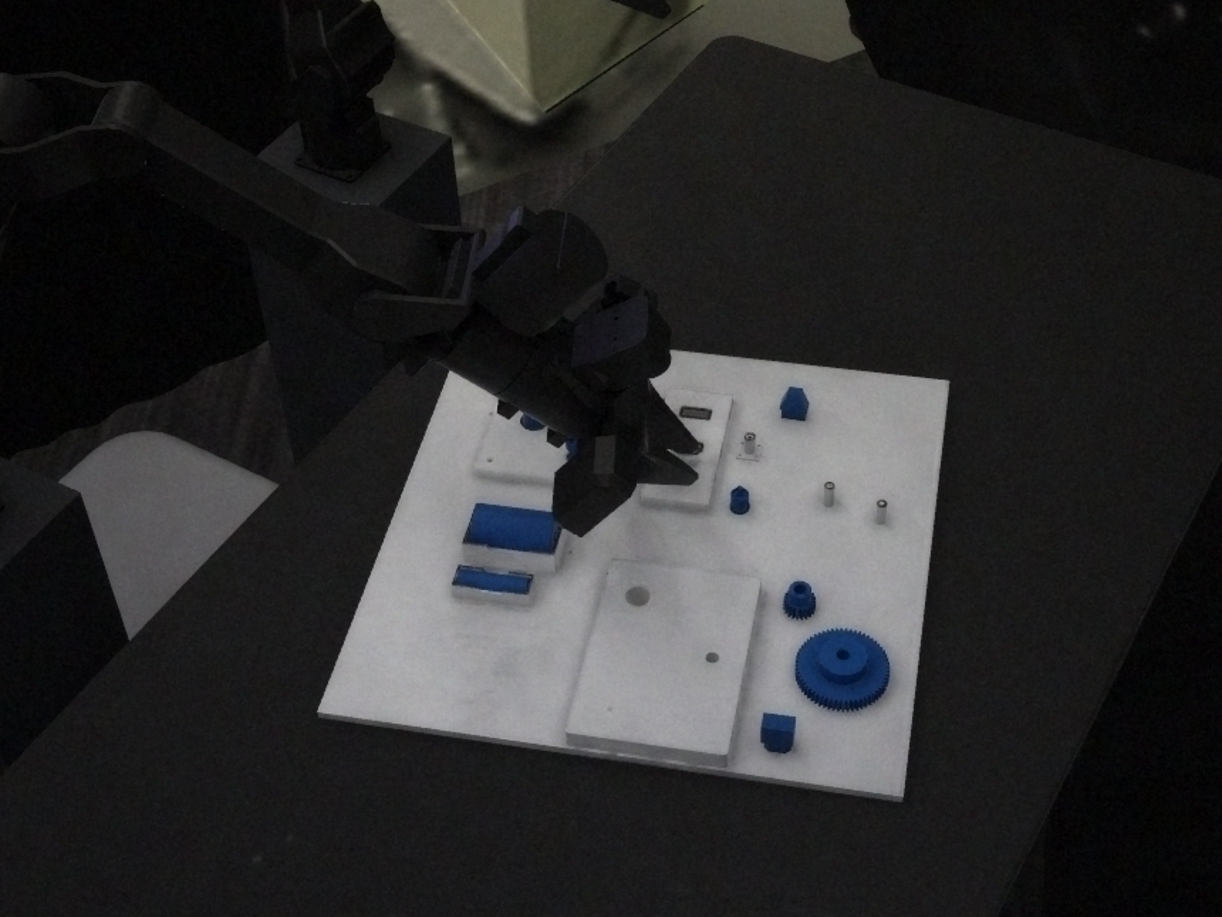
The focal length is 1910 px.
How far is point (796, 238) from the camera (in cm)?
161.2
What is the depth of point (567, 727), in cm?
122.4
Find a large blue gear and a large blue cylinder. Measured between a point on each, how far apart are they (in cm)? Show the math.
Large blue gear: pixel (843, 666), depth ~ 124.6 cm
Large blue cylinder: pixel (485, 521), depth ~ 133.1 cm
Offset in the image plane ~ 25.6 cm
Depth offset = 133.1 - 124.6 = 8.5 cm
Distance = sqrt(offset in the image plane**2 + depth offset**2) = sqrt(25.6**2 + 8.5**2) = 27.0 cm
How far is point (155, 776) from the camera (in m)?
1.23
